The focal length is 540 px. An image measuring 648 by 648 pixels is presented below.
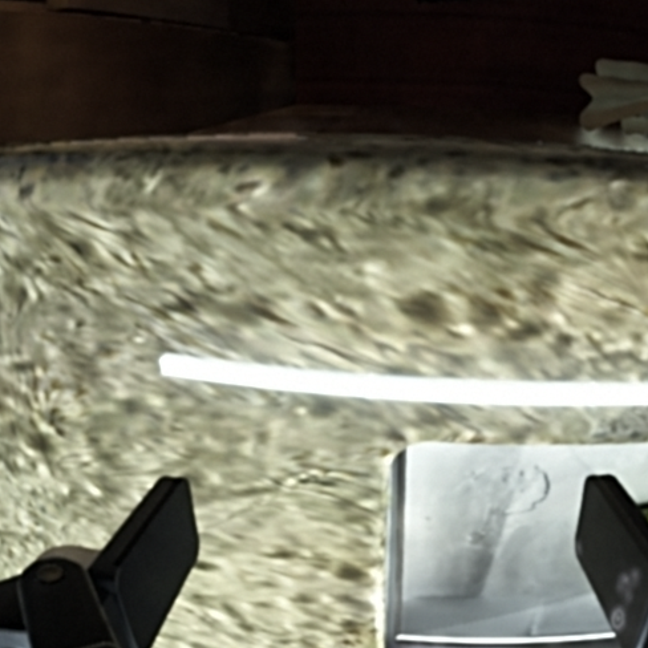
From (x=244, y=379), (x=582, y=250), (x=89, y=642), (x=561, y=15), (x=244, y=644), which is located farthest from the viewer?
(x=561, y=15)

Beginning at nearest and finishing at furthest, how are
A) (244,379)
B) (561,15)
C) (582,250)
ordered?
1. (582,250)
2. (244,379)
3. (561,15)

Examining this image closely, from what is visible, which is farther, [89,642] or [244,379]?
[244,379]

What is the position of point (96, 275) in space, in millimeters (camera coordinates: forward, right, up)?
(171, -76, 14)

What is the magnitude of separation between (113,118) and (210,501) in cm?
29.7

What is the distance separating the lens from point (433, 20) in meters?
0.837

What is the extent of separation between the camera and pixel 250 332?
0.167 m

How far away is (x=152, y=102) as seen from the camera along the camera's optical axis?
1.376 feet

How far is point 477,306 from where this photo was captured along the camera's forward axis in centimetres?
14.8

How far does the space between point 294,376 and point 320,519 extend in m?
0.065

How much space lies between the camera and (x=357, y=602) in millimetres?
220

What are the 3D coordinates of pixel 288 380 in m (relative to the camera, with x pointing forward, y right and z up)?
(0.172, -0.011, -0.018)

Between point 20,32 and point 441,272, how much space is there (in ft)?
0.927

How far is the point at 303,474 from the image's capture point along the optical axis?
0.189 metres

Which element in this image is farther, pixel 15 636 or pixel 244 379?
pixel 244 379

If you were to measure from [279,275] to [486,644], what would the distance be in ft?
1.604

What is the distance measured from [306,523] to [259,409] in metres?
0.055

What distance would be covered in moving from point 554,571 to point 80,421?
1.312 ft

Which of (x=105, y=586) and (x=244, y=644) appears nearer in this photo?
(x=105, y=586)

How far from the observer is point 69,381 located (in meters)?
0.195

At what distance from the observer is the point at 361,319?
157 mm

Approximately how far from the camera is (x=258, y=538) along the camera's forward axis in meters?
0.211

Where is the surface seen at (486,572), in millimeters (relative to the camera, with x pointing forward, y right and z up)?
(422, 132, -219)
